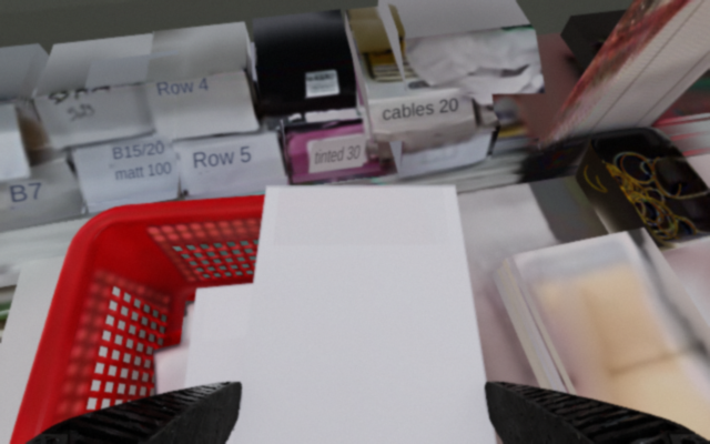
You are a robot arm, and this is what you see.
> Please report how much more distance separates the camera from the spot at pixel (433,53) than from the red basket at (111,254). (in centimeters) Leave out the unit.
8.2
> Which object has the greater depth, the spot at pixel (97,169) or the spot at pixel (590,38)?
spot at pixel (590,38)
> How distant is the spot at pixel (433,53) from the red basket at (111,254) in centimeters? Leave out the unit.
25.6
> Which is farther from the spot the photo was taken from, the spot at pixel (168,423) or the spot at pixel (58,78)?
spot at pixel (58,78)
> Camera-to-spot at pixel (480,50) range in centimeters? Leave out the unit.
27.2
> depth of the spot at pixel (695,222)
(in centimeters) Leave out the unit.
25.1
